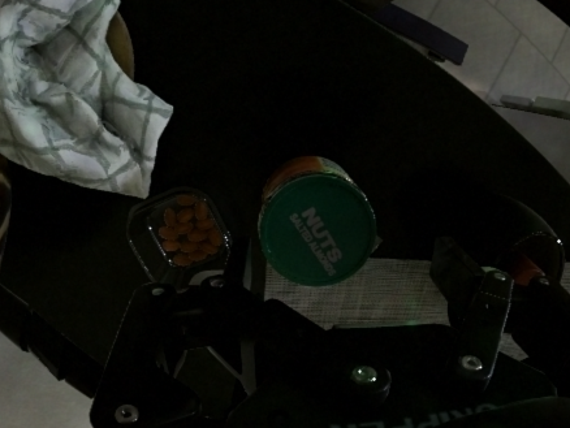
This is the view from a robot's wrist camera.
From this photo, how wide is the green lid?
A. 0.329 meters B. 0.084 meters C. 0.166 meters D. 0.042 meters
B
The orange container seen at (297, 171) from the checked white cloth seen at (56, 128), distance?
A. 0.088 meters B. 0.191 meters
B
Let me know the depth of the checked white cloth seen at (56, 128).
A. 0.111 meters B. 0.238 meters C. 0.510 meters
B
